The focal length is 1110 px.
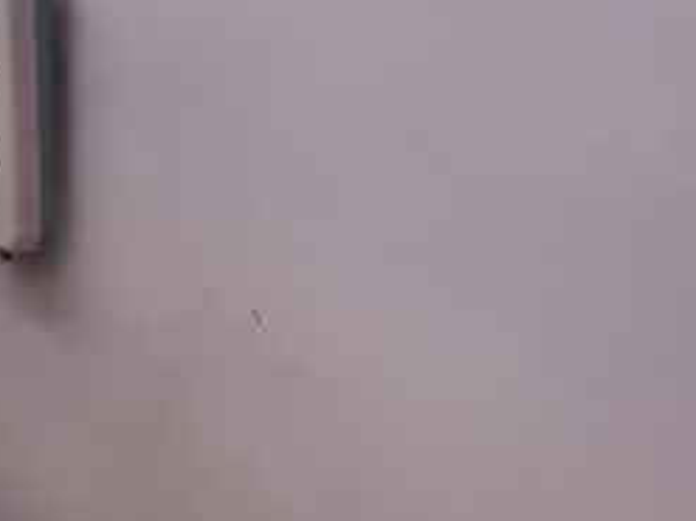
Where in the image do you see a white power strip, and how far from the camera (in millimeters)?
(4, 105), 646 millimeters

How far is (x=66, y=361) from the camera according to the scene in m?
0.704

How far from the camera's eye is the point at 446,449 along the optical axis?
51.0cm

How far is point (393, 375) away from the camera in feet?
1.725

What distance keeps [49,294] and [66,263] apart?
2.8 cm

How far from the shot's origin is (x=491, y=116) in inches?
18.39

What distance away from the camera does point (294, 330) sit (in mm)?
566

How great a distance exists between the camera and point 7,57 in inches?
25.03

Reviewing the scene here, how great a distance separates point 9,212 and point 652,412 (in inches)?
15.59

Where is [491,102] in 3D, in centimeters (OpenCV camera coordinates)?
(6.1, -6.7, 46.6)

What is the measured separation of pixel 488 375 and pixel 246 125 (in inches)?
7.19

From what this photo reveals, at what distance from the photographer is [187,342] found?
623 millimetres

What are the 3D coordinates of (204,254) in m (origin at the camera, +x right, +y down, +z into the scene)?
(-0.076, -0.004, 0.604)

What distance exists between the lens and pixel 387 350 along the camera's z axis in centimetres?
52.6
